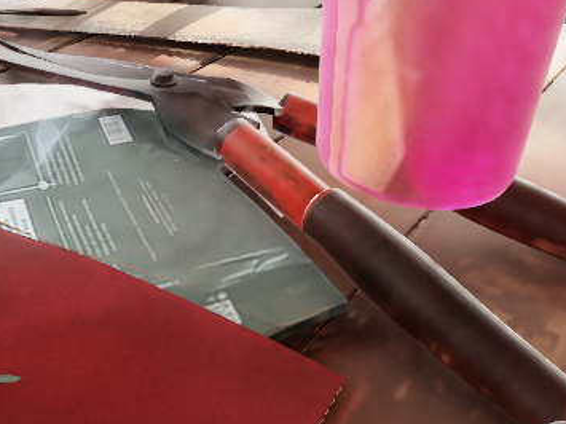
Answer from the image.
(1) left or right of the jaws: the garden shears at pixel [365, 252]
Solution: right
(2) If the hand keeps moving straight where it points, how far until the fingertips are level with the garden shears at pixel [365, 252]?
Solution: 0.234 metres
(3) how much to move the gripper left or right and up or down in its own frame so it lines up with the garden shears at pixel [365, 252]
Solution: right: 0.091 metres, then down: 0.107 metres
